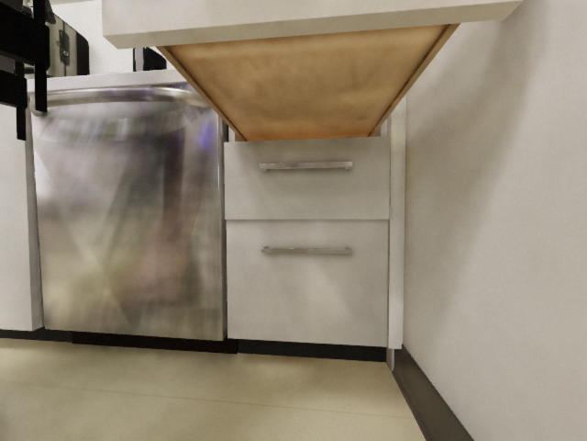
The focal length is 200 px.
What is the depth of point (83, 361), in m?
0.617
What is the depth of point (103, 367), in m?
0.590
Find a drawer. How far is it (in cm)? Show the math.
Pixel: (267, 175)
Opposite edges: (224, 177), (389, 177)
Size in the image = 389 − 224 = 165 px
Actual size ≈ 44.6 cm
Distance = focal length × actual size / size in the image = 200 × 44.6 / 165 = 54.1 cm
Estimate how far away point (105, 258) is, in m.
0.596
